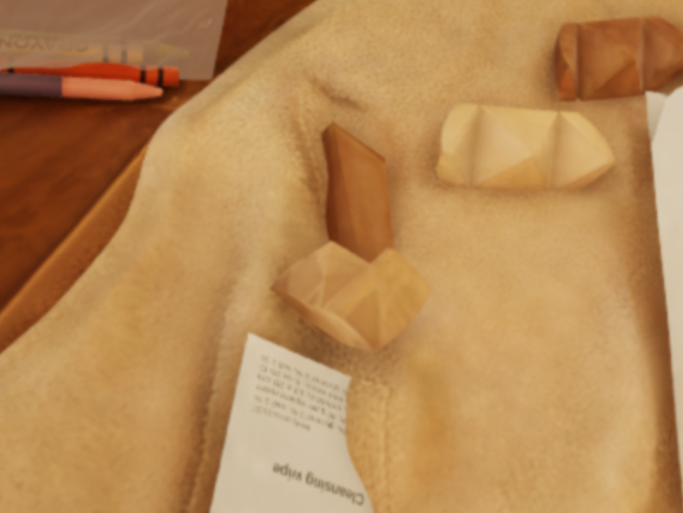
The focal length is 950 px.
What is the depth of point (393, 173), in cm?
36.7
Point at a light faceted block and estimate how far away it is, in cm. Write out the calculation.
Pixel: (477, 136)
Edge pixels: (522, 191), (529, 108)
Size in pixels = √((529 − 522)² + (191 − 108)²) = 83 px
Real size ≈ 3.3 cm
Distance = focal length × real size ÷ size in pixels = 950 × 3.3 ÷ 83 = 37.8 cm
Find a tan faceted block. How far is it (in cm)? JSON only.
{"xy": [362, 309], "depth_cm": 27.7}
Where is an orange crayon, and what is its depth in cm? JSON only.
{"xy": [135, 73], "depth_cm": 36.0}
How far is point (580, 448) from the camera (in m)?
0.311
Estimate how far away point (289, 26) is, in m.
0.399
